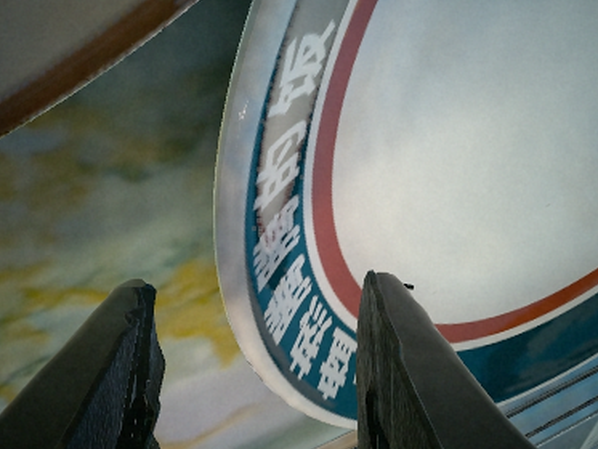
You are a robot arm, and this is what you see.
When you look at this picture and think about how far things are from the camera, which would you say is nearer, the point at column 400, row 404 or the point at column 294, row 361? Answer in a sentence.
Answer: The point at column 400, row 404 is nearer the lens.
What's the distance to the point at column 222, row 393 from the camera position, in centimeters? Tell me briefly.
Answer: Depth: 14.5cm.
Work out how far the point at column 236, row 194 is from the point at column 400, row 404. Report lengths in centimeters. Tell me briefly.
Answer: Roughly 3.2cm.
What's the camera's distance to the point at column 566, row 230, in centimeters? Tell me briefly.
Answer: Somewhere near 16.4cm.
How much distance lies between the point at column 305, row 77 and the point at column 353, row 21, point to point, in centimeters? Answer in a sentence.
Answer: That's roughly 1.1cm.
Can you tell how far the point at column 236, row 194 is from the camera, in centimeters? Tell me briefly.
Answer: Roughly 8.1cm from the viewpoint.
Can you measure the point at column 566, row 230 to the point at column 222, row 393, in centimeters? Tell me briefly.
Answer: Just about 9.0cm.
